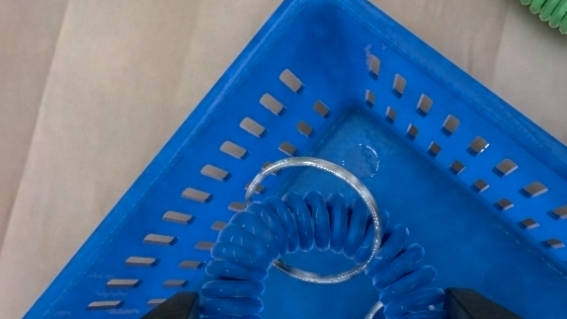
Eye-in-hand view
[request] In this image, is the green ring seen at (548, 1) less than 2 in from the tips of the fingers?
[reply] no
